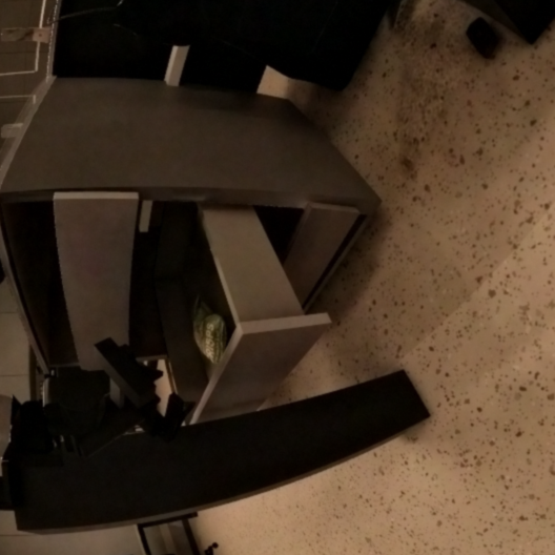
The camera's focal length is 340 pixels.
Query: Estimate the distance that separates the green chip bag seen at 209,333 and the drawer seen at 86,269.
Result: 29.5 cm.
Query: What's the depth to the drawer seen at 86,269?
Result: 57.2 cm.
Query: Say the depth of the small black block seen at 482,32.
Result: 48.9 cm.
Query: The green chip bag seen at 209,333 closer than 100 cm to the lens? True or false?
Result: True.
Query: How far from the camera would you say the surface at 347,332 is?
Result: 98.8 cm.
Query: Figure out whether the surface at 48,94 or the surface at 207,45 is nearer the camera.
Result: The surface at 48,94.
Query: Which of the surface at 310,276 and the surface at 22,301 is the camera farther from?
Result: The surface at 310,276.
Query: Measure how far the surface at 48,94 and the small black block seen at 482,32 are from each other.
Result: 103.7 cm.
